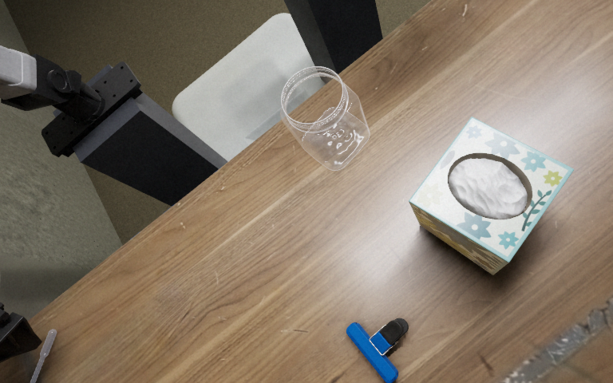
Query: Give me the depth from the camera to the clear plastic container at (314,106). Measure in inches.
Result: 24.9
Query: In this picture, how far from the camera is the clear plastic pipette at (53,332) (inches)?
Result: 26.3
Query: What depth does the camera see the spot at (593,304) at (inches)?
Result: 19.3
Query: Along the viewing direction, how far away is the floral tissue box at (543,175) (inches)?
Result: 16.8
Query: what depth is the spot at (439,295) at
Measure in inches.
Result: 21.2
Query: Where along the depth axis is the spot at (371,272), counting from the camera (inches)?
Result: 22.5
